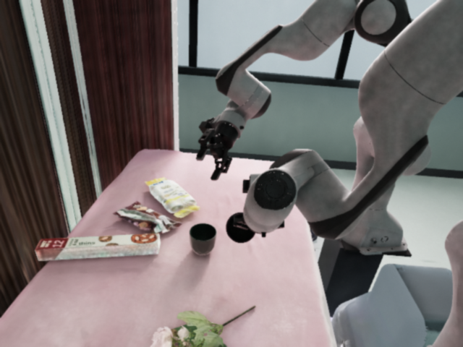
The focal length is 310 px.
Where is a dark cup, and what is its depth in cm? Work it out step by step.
Position in the image: (202, 236)
Edge pixels: (203, 223), (203, 255)
Apparent span = 255 - 223 = 32 px
Actual span ~ 9.2 cm
Distance from the camera = focal length * actual span / apparent span = 310 * 9.2 / 32 = 89.1 cm
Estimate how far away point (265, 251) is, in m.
0.931
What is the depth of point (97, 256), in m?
0.858
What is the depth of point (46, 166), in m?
0.933
